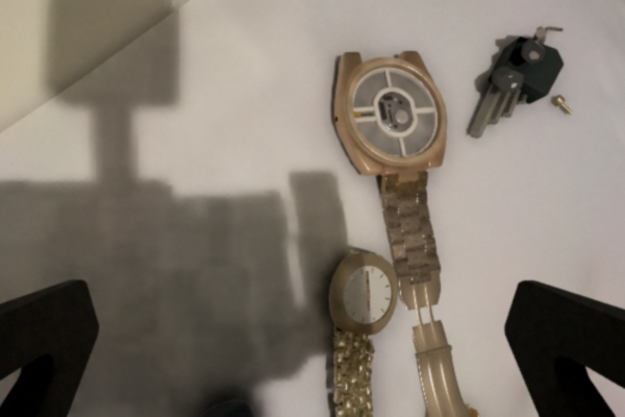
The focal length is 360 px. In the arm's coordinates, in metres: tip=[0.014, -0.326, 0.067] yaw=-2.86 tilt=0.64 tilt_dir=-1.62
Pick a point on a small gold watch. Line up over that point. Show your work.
Small gold watch: at (371, 302)
Going straight down, the gripper lands at: (253, 286)
Error right in the image ≈ 0.049 m
Error up in the image ≈ -0.007 m
Image right, in the arm's axes = (cos(yaw), sin(yaw)) = (cos(-2.86), sin(-2.86)) = (-0.961, -0.278)
Image up, in the arm's axes = (-sin(yaw), cos(yaw)) = (0.278, -0.961)
Move = error right · image right + error up · image up = 0.049 · (-0.961, -0.278) + (-0.007) · (0.278, -0.961) = (-0.049, -0.007) m
Goal = tip + move = (0.014, -0.326) + (-0.049, -0.007) = (-0.035, -0.333) m
Distance to move = √((-0.049)² + (-0.007)²) = 0.049 m
Lined up before the move (within 0.02 m)? 0.049 ≥ 0.02, so no
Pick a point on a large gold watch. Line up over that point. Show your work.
Large gold watch: at (392, 101)
Going straight down, the gripper lands at: (253, 286)
Error right in the image ≈ 0.062 m
Error up in the image ≈ 0.085 m
Image right, in the arm's axes = (cos(yaw), sin(yaw)) = (cos(-2.86), sin(-2.86)) = (-0.961, -0.278)
Image up, in the arm's axes = (-sin(yaw), cos(yaw)) = (0.278, -0.961)
Move = error right · image right + error up · image up = 0.062 · (-0.961, -0.278) + 0.085 · (0.278, -0.961) = (-0.036, -0.099) m
Goal = tip + move = (0.014, -0.326) + (-0.036, -0.099) = (-0.022, -0.425) m
Distance to move = √((-0.036)² + (-0.099)²) = 0.105 m
Lined up before the move (within 0.02 m)? 0.105 ≥ 0.02, so no
